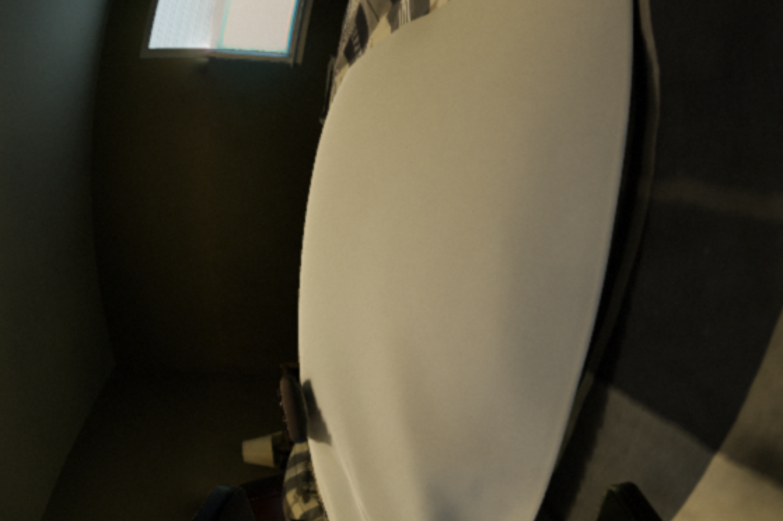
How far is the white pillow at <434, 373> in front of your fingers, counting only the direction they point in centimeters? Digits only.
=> 6.9
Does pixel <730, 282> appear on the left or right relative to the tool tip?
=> right
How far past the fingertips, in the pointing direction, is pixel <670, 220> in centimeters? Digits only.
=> 3.7
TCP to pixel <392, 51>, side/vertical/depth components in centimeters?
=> left 1.7, then up 16.2, then forward 13.9
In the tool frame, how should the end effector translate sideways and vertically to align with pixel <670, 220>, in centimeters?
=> right 8.3, then up 6.6
